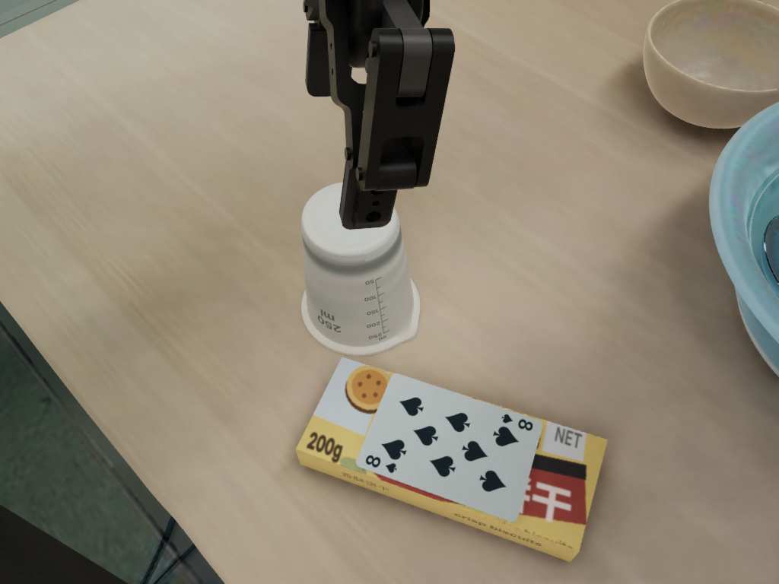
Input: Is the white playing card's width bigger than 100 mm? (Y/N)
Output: N.
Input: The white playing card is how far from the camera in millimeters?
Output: Depth: 342 mm.
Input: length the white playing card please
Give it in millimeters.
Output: 86 mm end to end.
